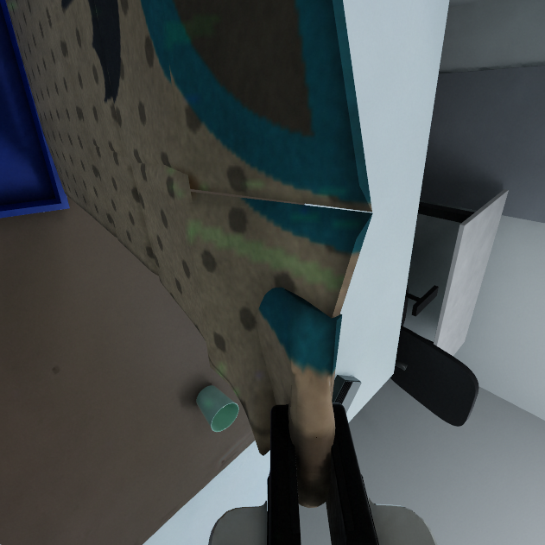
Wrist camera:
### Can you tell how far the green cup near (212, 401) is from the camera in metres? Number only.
0.735

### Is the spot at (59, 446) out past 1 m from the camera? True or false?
False

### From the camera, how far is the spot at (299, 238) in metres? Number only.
0.087

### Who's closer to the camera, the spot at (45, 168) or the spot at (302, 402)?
spot at (302, 402)

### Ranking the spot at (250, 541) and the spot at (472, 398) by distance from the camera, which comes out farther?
spot at (472, 398)

